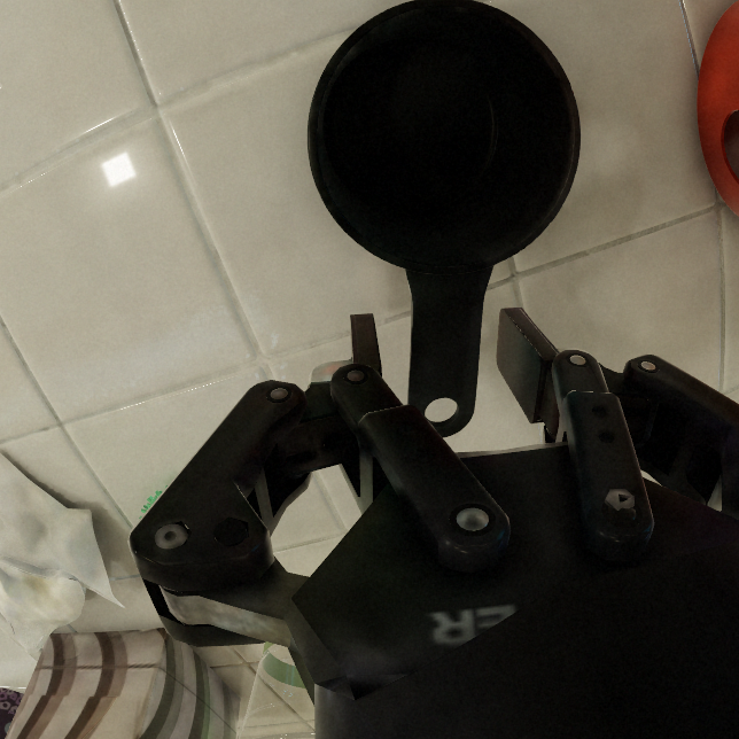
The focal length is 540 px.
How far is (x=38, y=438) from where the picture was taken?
0.24 meters

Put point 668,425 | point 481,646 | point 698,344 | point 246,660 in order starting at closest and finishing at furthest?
1. point 481,646
2. point 668,425
3. point 698,344
4. point 246,660

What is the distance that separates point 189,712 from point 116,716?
0.06 meters

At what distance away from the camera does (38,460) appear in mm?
243

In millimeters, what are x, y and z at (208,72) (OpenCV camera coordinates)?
(-58, -107, 167)

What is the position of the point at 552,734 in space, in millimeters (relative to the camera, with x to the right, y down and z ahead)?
(15, 31, 36)

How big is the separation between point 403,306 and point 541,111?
9.8 cm

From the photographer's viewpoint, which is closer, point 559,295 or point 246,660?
point 559,295

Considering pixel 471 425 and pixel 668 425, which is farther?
pixel 471 425

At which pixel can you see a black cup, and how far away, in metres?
(389, 133), 0.183 metres

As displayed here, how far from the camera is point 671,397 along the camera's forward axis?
0.384 ft

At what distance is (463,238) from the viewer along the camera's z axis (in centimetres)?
16.7

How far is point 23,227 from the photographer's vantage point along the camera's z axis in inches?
7.34

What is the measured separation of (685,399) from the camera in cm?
11.3

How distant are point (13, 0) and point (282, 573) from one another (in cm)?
22.3

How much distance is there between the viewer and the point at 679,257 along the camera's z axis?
0.22 metres

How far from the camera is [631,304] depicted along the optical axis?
0.23 m

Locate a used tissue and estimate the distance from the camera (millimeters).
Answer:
(33, 615), 275 millimeters

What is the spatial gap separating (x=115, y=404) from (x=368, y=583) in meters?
0.19
